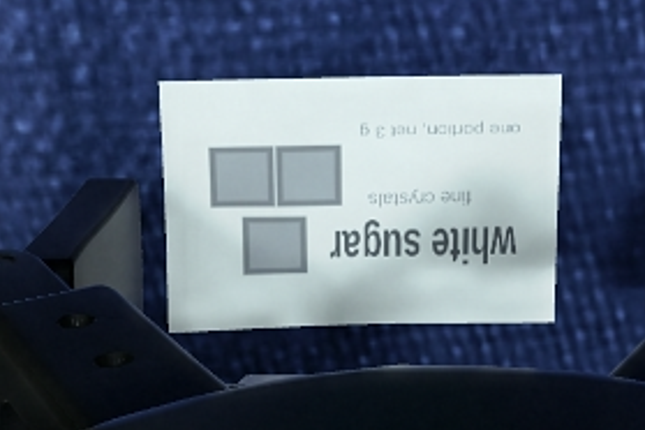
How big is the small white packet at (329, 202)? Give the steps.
Physical span: about 5.7 cm
Endpoints: (164, 207), (556, 196)
Span in pixels = sqrt((556 - 164)^2 + (207 - 196)^2) = 392 px
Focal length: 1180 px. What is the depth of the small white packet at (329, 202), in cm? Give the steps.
Distance from the camera = focal length * physical span / span in pixels = 1180 * 5.7 / 392 = 17.2 cm
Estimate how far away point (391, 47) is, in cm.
17.0
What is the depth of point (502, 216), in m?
0.171
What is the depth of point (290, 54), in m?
0.171
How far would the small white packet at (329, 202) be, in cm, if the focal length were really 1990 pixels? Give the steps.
Distance from the camera = focal length * physical span / span in pixels = 1990 * 5.7 / 392 = 28.9 cm
